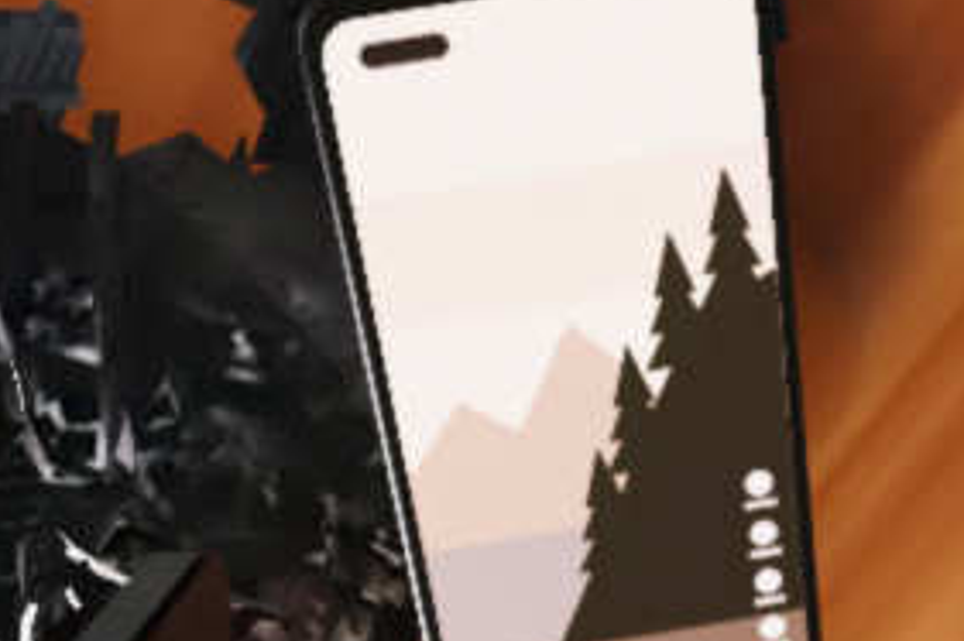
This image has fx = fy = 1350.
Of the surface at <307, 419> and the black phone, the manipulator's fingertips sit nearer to the black phone.
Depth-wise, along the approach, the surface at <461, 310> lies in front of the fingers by 9 centimetres.
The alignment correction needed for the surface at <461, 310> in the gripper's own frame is 3 centimetres left and 1 centimetre up.
